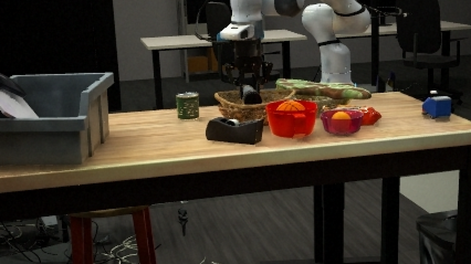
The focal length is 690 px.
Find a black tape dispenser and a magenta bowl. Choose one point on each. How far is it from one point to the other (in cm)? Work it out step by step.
Black tape dispenser: at (255, 127), depth ≈ 177.5 cm
Magenta bowl: at (338, 126), depth ≈ 185.8 cm
Offset across the image ≈ 21.9 cm
Depth offset = 185.8 - 177.5 = 8.3 cm
Straight-line distance = √(offset across the image² + depth offset²) = √(21.9² + 8.3²) = 23.4 cm
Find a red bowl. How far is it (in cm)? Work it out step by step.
Pixel: (303, 126)
Edge pixels: (267, 119), (315, 119)
Size in pixels = 315 - 267 = 48 px
True size ≈ 12.7 cm
Distance = focal length · true size / size in pixels = 690 · 12.7 / 48 = 182.6 cm
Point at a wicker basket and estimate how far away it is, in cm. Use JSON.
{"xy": [291, 93], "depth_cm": 198.5}
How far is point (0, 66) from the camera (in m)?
2.811
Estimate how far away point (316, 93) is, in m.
2.080
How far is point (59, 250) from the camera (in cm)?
310.6
